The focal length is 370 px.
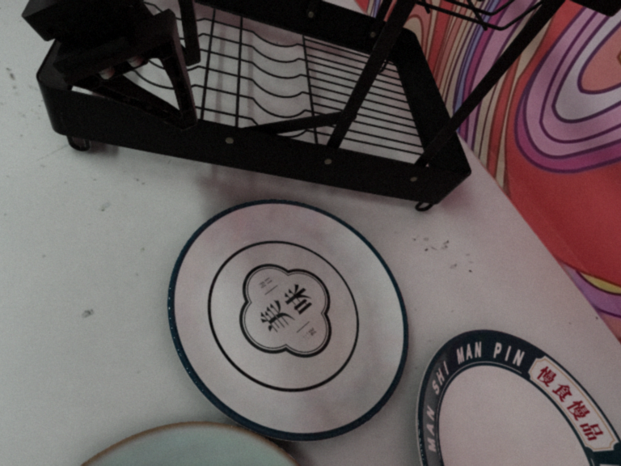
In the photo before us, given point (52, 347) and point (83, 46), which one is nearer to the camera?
point (83, 46)

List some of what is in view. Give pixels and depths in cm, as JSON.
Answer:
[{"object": "black dish rack", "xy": [368, 175], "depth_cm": 37.6}, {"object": "white plate", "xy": [240, 309], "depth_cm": 29.2}]

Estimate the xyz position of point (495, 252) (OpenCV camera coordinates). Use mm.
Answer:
(215, 22, 451)

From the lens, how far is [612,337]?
439mm

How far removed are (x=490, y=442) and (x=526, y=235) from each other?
0.904 ft

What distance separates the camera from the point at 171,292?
0.259 metres

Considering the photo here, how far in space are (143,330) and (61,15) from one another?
20.0cm

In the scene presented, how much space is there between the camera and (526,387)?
1.148 feet

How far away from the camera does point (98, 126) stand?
298 millimetres

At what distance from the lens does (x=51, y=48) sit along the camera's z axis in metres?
0.285

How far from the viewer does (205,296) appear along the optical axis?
284 millimetres

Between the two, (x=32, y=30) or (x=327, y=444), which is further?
(x=32, y=30)

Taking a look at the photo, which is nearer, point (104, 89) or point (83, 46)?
point (83, 46)

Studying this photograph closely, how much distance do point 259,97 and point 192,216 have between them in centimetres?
20.5

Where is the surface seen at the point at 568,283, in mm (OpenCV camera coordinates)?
(305, 60, 465)

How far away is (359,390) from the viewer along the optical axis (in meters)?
0.282

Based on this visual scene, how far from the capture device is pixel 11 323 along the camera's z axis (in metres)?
0.235

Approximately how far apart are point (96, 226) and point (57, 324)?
0.274 ft
